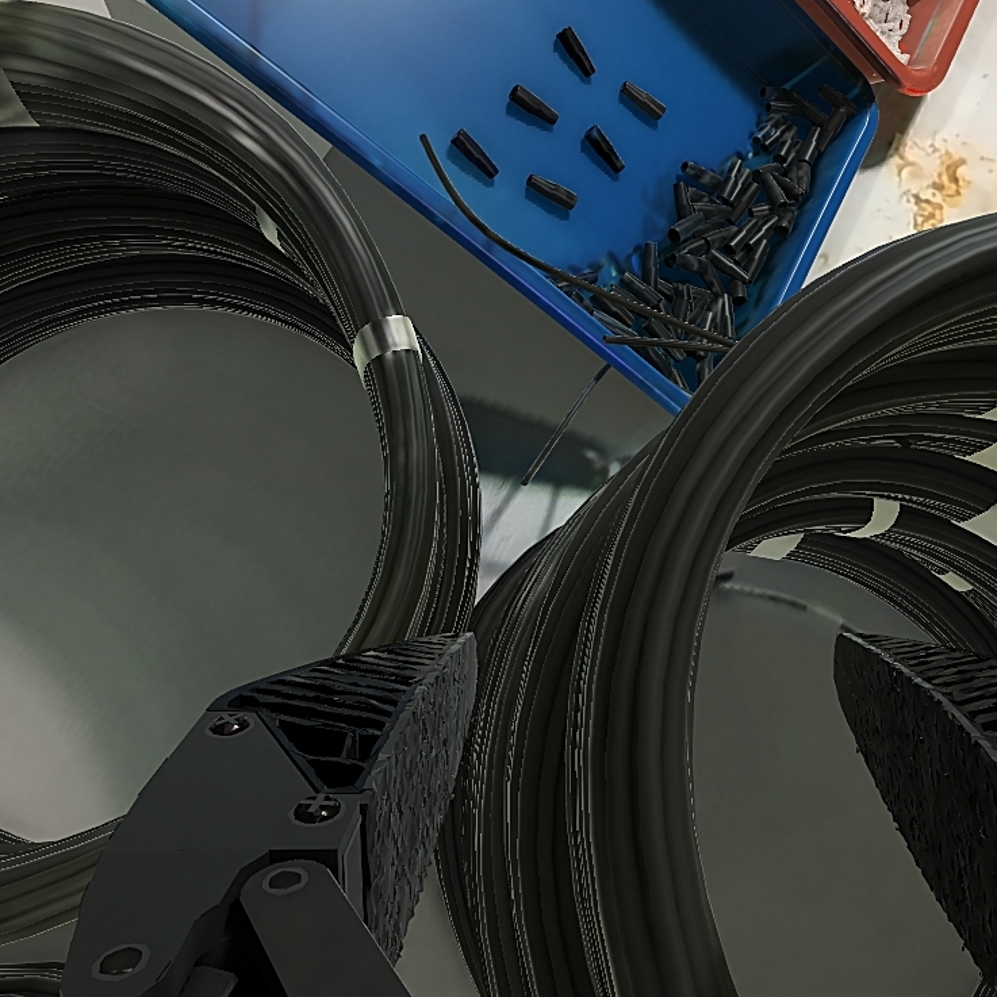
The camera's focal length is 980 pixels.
I'd like the distance from the camera to pixel <482, 877>. I need it in cm. Digits only.
23.4
Please report the left/right offset of pixel <482, 877> from the gripper. I need it in cm. Digits only. Count left as positive.
3.8
Per the end effector's camera, does it need to go up or down to point at pixel <482, 877>?
down
